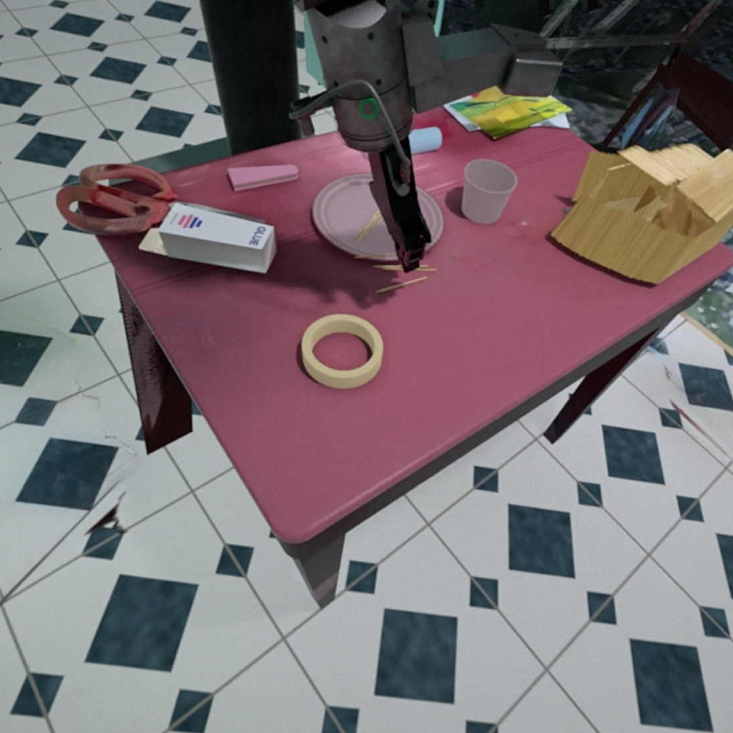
depth at the pink sanding block at (266,177): 21.9 inches
nearest to cam (the white glue box at (258,249)|the cup at (482,183)): the white glue box
required jaw opening for the cup at (482,183): 2.2 inches
the white glue box at (258,249) width across: 2.0 inches
